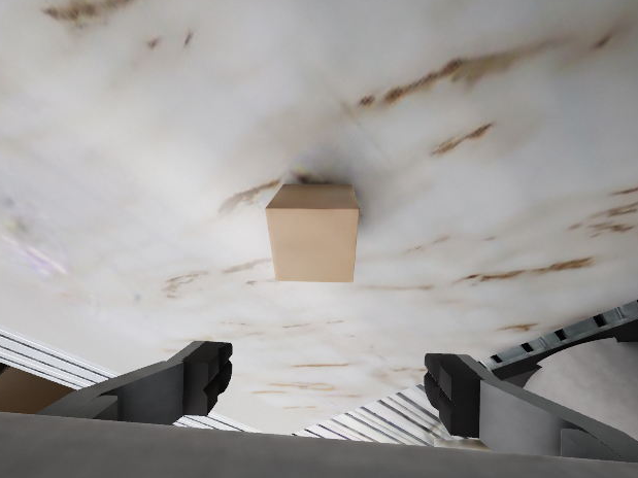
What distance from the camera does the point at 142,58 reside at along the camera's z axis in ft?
0.459

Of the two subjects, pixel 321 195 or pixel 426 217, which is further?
pixel 426 217

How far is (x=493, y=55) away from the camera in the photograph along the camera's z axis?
0.135 m

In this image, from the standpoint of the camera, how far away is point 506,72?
0.139m

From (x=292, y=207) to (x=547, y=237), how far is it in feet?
0.799

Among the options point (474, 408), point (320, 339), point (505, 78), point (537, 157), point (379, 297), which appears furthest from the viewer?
point (320, 339)

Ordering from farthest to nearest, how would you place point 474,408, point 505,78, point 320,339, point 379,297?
1. point 320,339
2. point 379,297
3. point 505,78
4. point 474,408

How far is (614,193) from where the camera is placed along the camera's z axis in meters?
0.175

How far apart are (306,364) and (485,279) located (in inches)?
10.50

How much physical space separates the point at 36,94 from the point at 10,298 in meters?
0.297

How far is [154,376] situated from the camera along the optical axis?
5.9 centimetres

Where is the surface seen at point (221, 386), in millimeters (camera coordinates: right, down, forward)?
(-37, 56, 76)

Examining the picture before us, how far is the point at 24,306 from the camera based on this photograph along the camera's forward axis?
271 mm

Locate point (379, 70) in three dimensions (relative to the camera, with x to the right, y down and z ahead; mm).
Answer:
(41, -114, 140)

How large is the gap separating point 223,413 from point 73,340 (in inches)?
11.56

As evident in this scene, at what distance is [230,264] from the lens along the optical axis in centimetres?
22.4

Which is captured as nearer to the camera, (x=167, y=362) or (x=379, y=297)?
(x=167, y=362)

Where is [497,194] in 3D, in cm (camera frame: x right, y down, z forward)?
(15.3, -3.8, 17.8)

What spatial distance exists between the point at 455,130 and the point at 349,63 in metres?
0.091

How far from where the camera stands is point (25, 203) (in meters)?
0.196

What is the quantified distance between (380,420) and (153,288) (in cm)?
47.1

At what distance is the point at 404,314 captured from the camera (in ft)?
0.832

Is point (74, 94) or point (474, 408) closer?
point (474, 408)
